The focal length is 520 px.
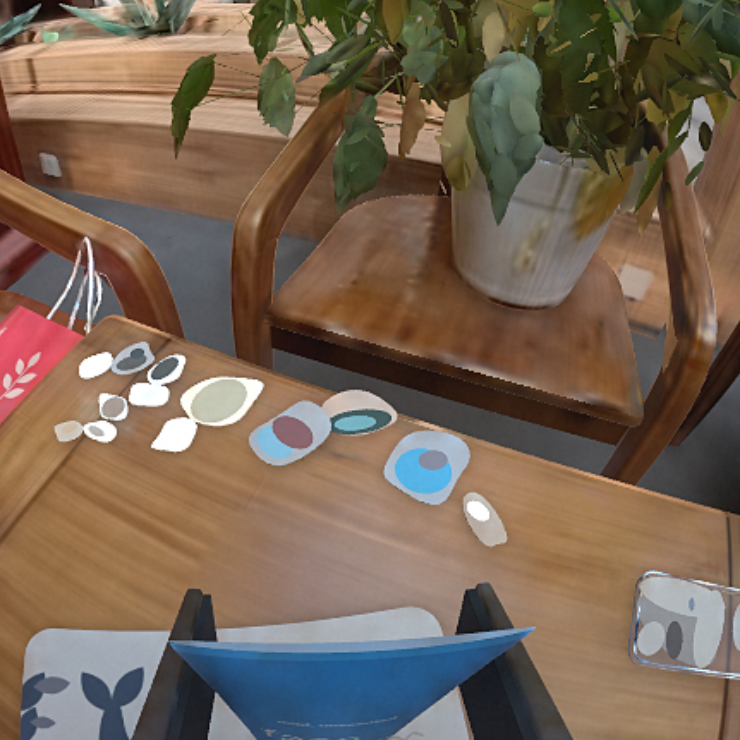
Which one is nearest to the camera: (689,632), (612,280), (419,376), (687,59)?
(689,632)

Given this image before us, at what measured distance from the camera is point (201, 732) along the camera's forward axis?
99 mm

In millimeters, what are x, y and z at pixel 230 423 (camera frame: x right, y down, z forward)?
(-108, 42, 396)

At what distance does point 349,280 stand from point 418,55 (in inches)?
16.04

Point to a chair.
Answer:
(412,299)

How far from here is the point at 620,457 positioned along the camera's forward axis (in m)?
0.73

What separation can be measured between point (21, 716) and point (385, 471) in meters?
0.30

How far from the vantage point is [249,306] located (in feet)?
2.35

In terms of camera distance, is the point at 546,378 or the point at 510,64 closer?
the point at 510,64

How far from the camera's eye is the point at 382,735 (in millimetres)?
126

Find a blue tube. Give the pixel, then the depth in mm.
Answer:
[282,689], 97 mm

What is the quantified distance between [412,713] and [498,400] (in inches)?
26.06

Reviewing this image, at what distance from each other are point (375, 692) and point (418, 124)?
1.999 ft

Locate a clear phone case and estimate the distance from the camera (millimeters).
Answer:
(697, 636), 286 millimeters

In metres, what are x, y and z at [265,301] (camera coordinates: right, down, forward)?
(-0.153, -0.100, 0.747)

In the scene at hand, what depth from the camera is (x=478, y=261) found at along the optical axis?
2.528 ft

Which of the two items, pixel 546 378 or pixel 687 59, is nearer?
pixel 687 59

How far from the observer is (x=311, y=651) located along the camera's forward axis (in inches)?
3.36

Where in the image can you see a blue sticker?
(442, 459)

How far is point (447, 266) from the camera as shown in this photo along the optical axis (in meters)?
0.88

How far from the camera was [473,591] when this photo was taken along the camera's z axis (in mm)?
130
